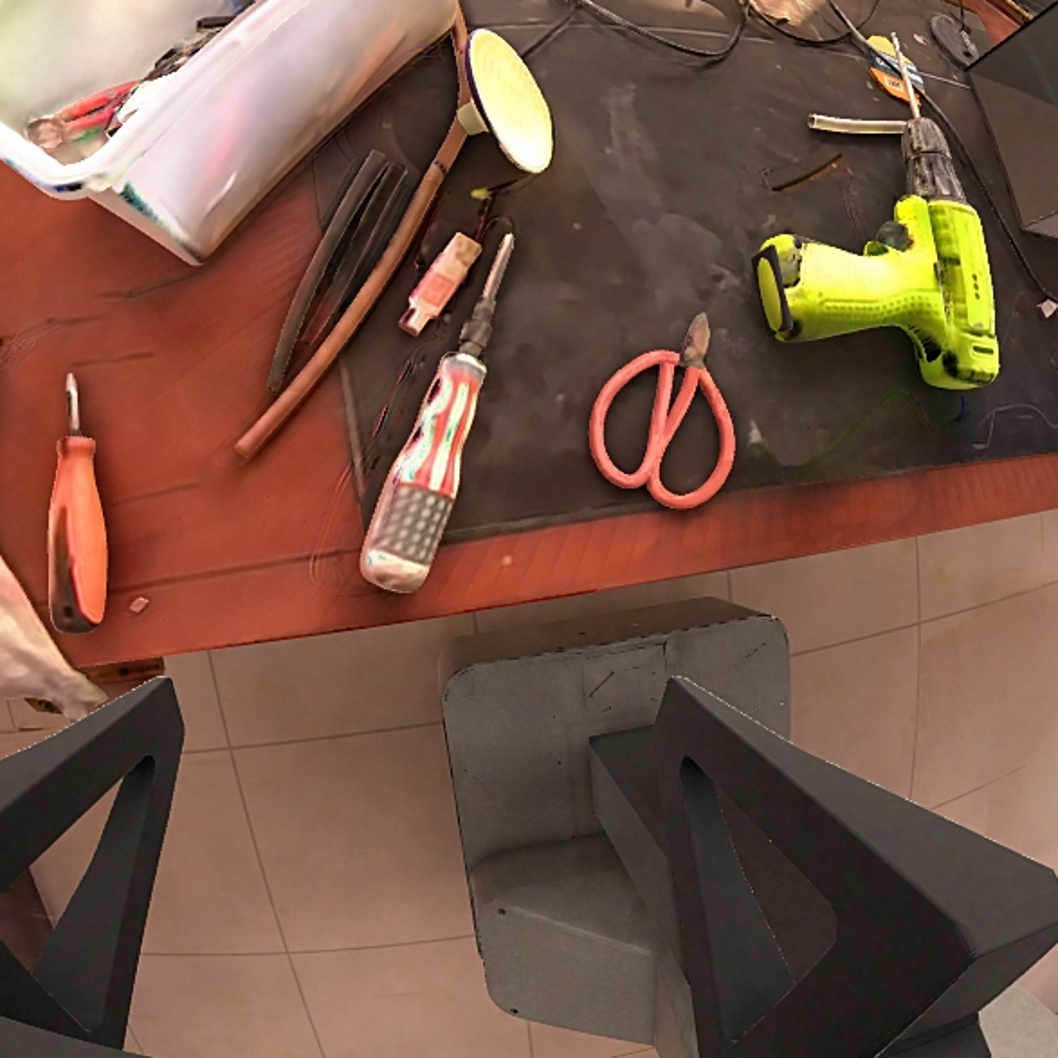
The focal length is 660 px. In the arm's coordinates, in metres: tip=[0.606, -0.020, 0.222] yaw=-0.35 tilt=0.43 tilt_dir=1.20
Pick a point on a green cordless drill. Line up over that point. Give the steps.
Green cordless drill: at (900, 271)
Where the gripper would land: (420, 580)
Offset right in the image ≈ 0.268 m
Offset up in the image ≈ 0.184 m
Image right, in the arm's axes = (cos(yaw), sin(yaw)) = (cos(-0.35), sin(-0.35)) = (0.939, -0.343)
Image up, in the arm's axes = (-sin(yaw), cos(yaw)) = (0.343, 0.939)
Move = offset right × image right + offset up × image up = 0.268 × (0.939, -0.343) + 0.184 × (0.343, 0.939) = (0.315, 0.081) m
Goal = tip + move = (0.606, -0.020) + (0.315, 0.081) = (0.921, 0.061) m
Length of the move = √(0.315² + 0.081²) = 0.325 m
Already lined up (within 0.02 m)? 0.325 ≥ 0.02, so no
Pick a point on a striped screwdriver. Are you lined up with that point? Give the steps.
Striped screwdriver: at (424, 471)
Where the gripper would land: (420, 580)
Offset right in the image ≈ 0.000 m
Offset up in the image ≈ 0.051 m
Image right, in the arm's axes = (cos(yaw), sin(yaw)) = (cos(-0.35), sin(-0.35)) = (0.939, -0.343)
Image up, in the arm's axes = (-sin(yaw), cos(yaw)) = (0.343, 0.939)
Move = offset right × image right + offset up × image up = 0.000 × (0.939, -0.343) + 0.051 × (0.343, 0.939) = (0.017, 0.048) m
Goal = tip + move = (0.606, -0.020) + (0.017, 0.048) = (0.623, 0.028) m
Length of the move = √(0.017² + 0.048²) = 0.051 m
Lined up (within 0.02 m)? 0.051 ≥ 0.02, so no
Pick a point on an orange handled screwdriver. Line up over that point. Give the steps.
Orange handled screwdriver: at (87, 579)
Where the gripper would land: (420, 580)
Offset right in the image ≈ -0.171 m
Offset up in the image ≈ -0.004 m
Image right, in the arm's axes = (cos(yaw), sin(yaw)) = (cos(-0.35), sin(-0.35)) = (0.939, -0.343)
Image up, in the arm's axes = (-sin(yaw), cos(yaw)) = (0.343, 0.939)
Move = offset right × image right + offset up × image up = -0.171 × (0.939, -0.343) + (-0.004) × (0.343, 0.939) = (-0.162, 0.055) m
Goal = tip + move = (0.606, -0.020) + (-0.162, 0.055) = (0.444, 0.035) m
Length of the move = √((-0.162)² + 0.055²) = 0.171 m
Already lined up (within 0.02 m)? 0.171 ≥ 0.02, so no
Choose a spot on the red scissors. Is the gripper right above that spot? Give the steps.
Red scissors: at (662, 428)
Where the gripper would land: (420, 580)
Offset right in the image ≈ 0.124 m
Offset up in the image ≈ 0.080 m
Image right, in the arm's axes = (cos(yaw), sin(yaw)) = (cos(-0.35), sin(-0.35)) = (0.939, -0.343)
Image up, in the arm's axes = (-sin(yaw), cos(yaw)) = (0.343, 0.939)
Move = offset right × image right + offset up × image up = 0.124 × (0.939, -0.343) + 0.080 × (0.343, 0.939) = (0.144, 0.033) m
Goal = tip + move = (0.606, -0.020) + (0.144, 0.033) = (0.750, 0.013) m
Length of the move = √(0.144² + 0.033²) = 0.148 m
Lined up (within 0.02 m)? 0.148 ≥ 0.02, so no
